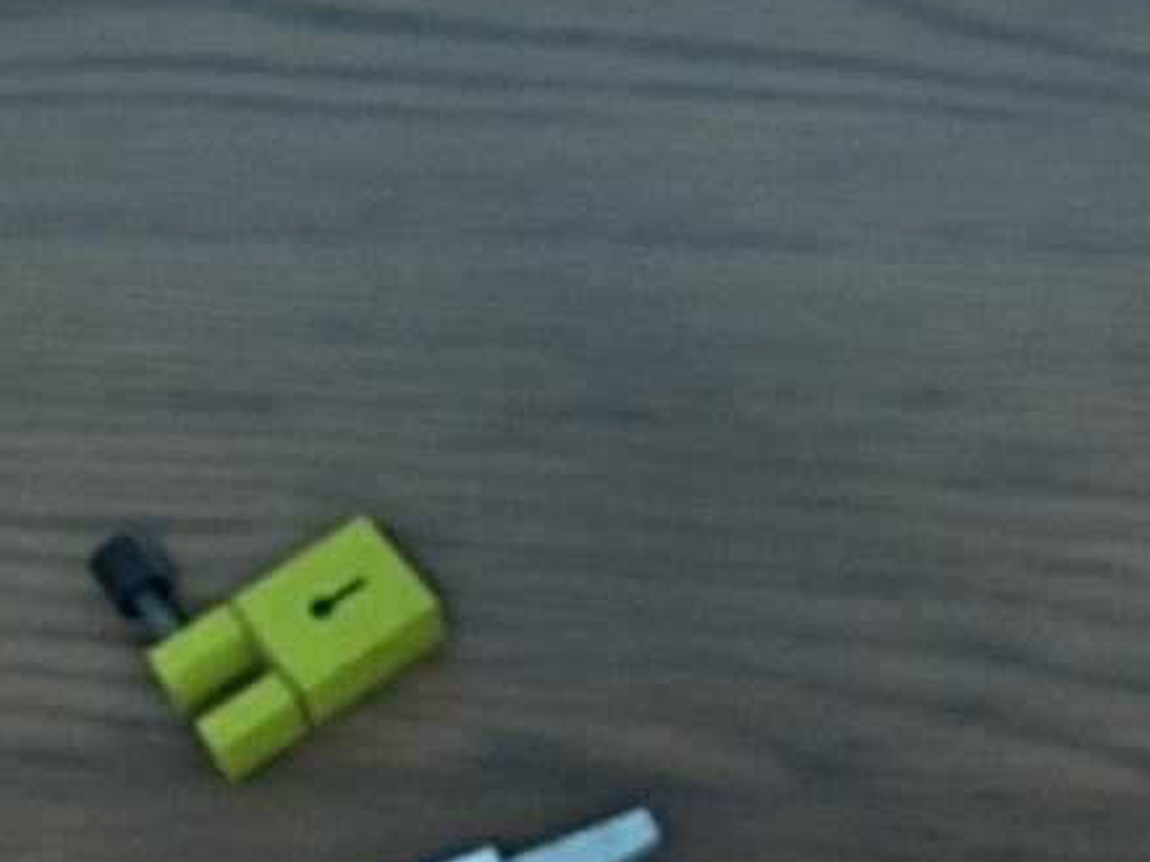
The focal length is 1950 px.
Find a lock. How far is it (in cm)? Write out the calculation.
Position in the image: (333, 622)
Edges: (155, 670), (370, 524)
Size in pixels = √((370 - 155)² + (670 - 524)²) = 260 px
Physical size ≈ 5.6 cm
Depth = focal length · physical size / size in pixels = 1950 · 5.6 / 260 = 42.0 cm
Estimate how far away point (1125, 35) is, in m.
0.538
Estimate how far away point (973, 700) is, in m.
0.406
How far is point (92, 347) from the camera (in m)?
0.496
